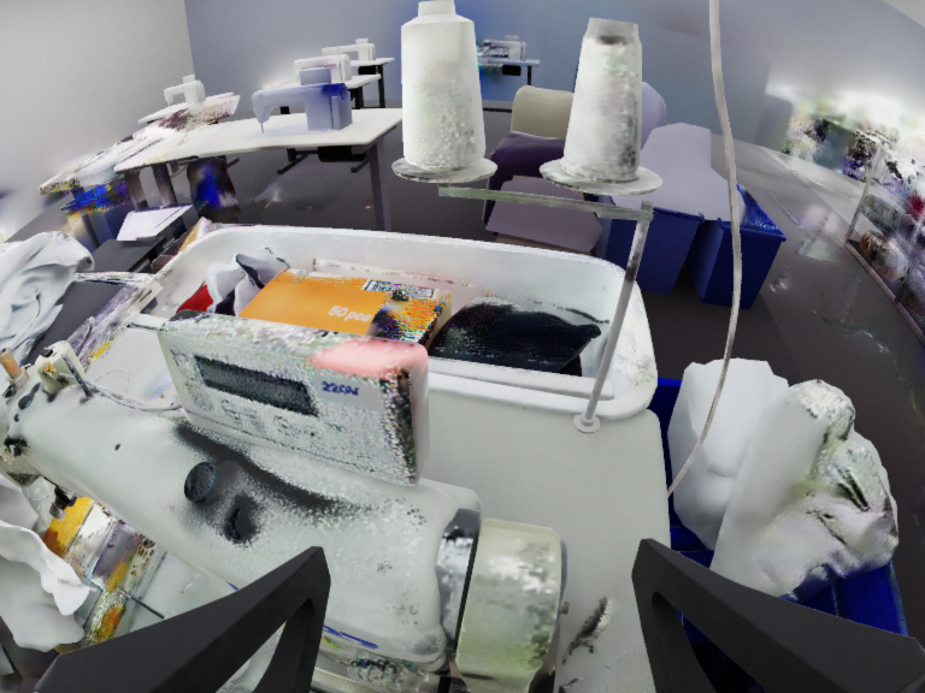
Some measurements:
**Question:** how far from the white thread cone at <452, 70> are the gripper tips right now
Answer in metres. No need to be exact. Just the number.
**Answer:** 0.29

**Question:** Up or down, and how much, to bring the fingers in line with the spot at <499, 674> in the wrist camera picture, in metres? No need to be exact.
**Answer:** down: 0.12

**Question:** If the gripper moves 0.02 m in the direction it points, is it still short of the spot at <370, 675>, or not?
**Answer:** yes

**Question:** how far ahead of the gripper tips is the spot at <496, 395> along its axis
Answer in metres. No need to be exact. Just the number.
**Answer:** 0.40

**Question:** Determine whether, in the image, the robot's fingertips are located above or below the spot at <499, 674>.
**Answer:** above

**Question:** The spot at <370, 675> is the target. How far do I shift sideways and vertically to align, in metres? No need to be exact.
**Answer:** left: 0.05, down: 0.14

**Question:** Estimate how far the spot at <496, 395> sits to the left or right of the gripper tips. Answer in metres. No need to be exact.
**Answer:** right: 0.03

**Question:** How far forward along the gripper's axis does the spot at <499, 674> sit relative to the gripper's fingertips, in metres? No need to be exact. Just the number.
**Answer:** 0.04

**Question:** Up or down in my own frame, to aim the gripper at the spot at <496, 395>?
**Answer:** down

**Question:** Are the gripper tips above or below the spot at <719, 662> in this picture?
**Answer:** above

